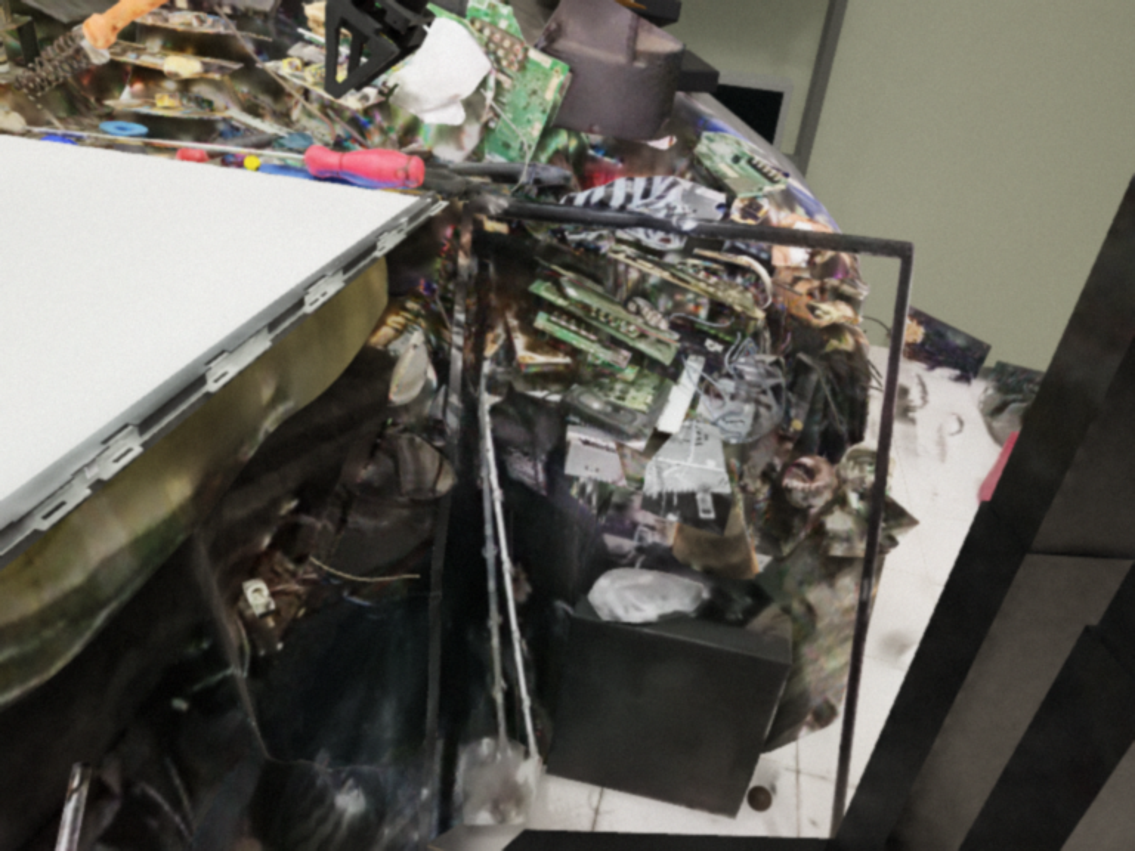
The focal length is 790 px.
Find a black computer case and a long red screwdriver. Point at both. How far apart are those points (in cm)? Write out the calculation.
Black computer case: at (692, 740), depth ≈ 117.9 cm
Long red screwdriver: at (395, 172), depth ≈ 76.5 cm
Gap in the image plane ≈ 79.7 cm
Depth gap = 117.9 − 76.5 = 41.4 cm
Straight-line distance = √(gap in the image plane² + depth gap²) = √(79.7² + 41.4²) = 89.8 cm
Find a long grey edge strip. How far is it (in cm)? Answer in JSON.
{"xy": [30, 491], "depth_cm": 29.2}
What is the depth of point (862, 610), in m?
1.102
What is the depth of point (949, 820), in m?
0.495
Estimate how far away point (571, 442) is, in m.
1.005
